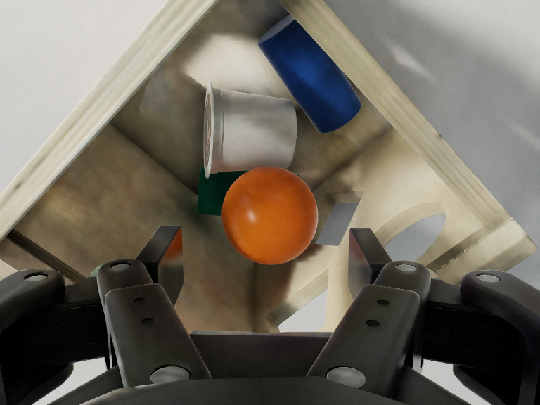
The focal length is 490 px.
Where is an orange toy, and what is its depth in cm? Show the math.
Location: (264, 203)
Opposite edges: (269, 166), (269, 265)
Apparent size = 265 − 166 = 99 px
True size ≈ 4.9 cm
Depth = focal length × true size ÷ apparent size = 490 × 4.9 ÷ 99 = 24.3 cm
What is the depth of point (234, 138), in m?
0.244
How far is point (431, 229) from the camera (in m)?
0.332
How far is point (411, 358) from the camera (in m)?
0.099
